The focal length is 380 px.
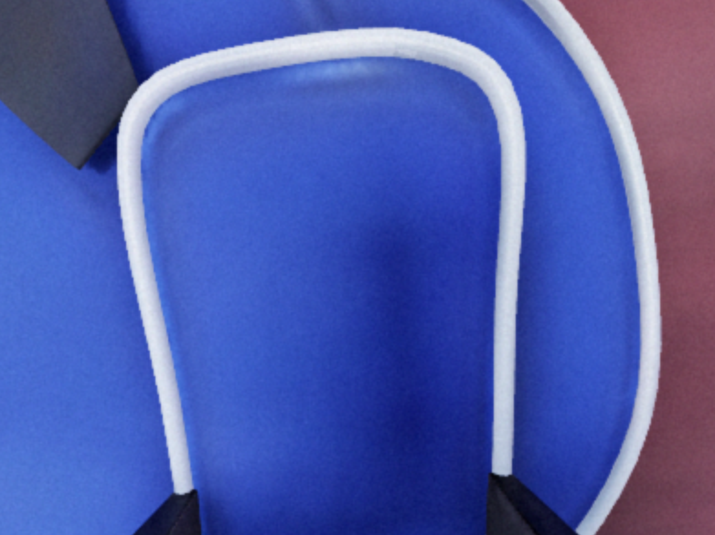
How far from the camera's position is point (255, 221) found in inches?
2.99

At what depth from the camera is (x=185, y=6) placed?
0.086m

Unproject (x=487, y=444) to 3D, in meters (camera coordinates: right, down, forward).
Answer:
(0.030, 0.041, 0.087)

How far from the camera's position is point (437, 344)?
83 millimetres

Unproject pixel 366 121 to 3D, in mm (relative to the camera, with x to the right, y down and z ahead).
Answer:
(1, -26, 76)

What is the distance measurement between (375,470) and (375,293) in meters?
0.041

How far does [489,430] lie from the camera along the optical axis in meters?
0.087

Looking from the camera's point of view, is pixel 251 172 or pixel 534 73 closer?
pixel 251 172

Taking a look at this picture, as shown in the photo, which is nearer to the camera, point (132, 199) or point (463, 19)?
point (132, 199)

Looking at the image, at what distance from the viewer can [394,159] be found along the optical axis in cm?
7.6

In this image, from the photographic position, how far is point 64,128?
77mm

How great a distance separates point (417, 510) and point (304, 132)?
0.281 ft

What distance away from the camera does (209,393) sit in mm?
79

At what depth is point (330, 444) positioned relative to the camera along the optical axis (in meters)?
0.081

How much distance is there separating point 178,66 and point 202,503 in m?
0.091

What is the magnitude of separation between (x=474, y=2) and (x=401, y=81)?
32 mm

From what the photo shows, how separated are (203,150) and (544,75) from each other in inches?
3.05

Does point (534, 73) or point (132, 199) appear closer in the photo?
point (132, 199)

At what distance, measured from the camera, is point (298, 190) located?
2.99 inches

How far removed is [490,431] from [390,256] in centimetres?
4.7

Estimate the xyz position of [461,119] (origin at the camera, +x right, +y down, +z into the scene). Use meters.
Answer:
(0.019, -0.026, 0.077)
